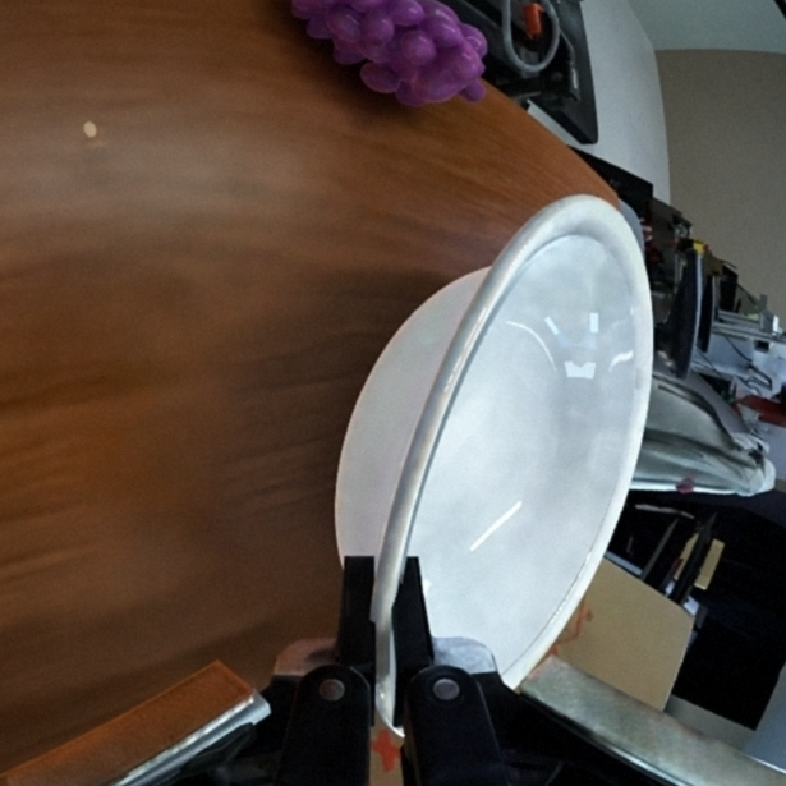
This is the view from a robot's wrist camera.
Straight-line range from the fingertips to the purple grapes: 15.8 centimetres.
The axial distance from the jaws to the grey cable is 19.9 centimetres.
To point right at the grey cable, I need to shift 12.2 centimetres right and 26.2 centimetres up.
